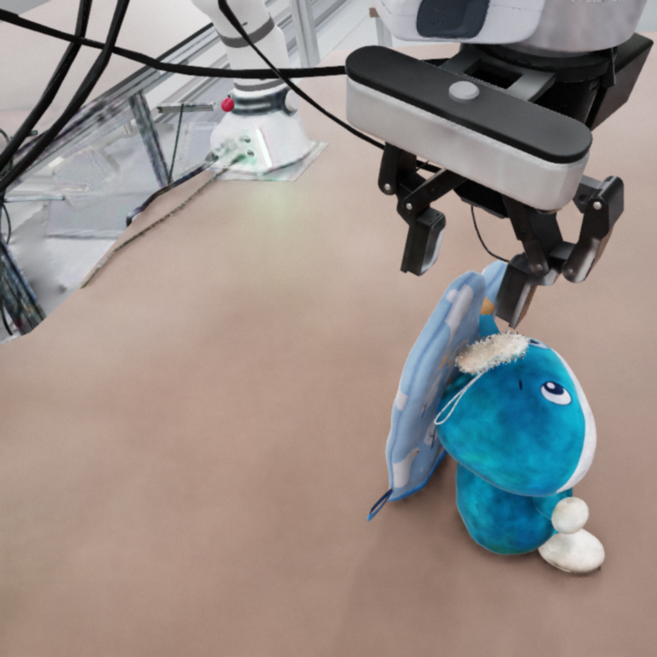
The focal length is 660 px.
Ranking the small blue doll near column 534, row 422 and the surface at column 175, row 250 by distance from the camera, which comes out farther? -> the surface at column 175, row 250
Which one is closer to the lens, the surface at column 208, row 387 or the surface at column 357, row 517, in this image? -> the surface at column 357, row 517
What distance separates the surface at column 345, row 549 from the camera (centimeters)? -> ~61.7 centimetres
